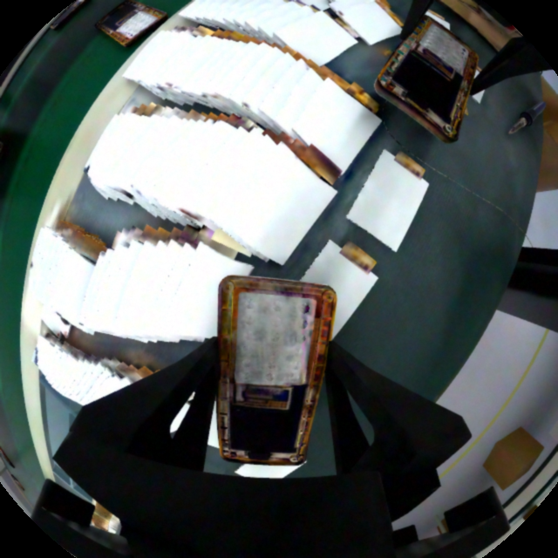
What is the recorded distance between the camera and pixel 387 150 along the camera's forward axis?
0.446 feet

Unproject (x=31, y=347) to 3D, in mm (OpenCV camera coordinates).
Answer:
(-287, 79, 160)

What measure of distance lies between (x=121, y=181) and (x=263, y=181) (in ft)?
0.31

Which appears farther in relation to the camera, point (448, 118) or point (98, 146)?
point (98, 146)

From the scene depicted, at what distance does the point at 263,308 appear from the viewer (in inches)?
4.26

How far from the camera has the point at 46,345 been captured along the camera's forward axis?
0.14m

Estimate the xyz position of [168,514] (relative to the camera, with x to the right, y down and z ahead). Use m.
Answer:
(-0.020, 0.042, 0.024)

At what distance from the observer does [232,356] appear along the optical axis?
11.2 centimetres

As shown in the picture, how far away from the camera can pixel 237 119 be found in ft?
0.40

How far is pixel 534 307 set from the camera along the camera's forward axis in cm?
23.8

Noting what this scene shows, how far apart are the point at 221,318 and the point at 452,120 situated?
0.17 metres

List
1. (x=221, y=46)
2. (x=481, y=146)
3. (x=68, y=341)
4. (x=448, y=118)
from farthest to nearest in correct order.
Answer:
(x=68, y=341) > (x=481, y=146) > (x=221, y=46) > (x=448, y=118)

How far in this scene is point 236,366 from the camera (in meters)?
0.11

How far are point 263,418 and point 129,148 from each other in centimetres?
18.7

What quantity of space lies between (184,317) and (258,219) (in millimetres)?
72

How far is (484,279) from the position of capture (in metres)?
0.15

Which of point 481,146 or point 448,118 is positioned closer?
point 448,118
